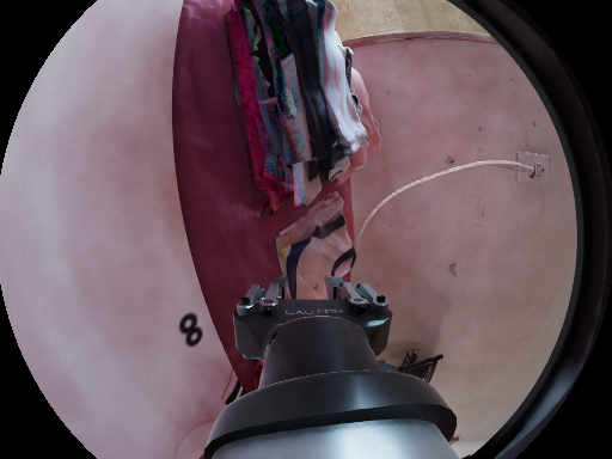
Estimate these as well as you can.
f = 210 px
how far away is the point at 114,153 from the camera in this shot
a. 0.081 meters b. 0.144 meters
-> a.
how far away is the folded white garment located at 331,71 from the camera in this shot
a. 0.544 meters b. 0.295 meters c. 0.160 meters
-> c.
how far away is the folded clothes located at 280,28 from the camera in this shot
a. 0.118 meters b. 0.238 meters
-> a.
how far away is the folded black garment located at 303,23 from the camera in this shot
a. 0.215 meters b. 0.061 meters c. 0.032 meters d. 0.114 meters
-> d.
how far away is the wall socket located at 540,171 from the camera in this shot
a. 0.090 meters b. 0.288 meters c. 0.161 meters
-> b.
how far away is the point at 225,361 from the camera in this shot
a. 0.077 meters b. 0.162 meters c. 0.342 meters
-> b.
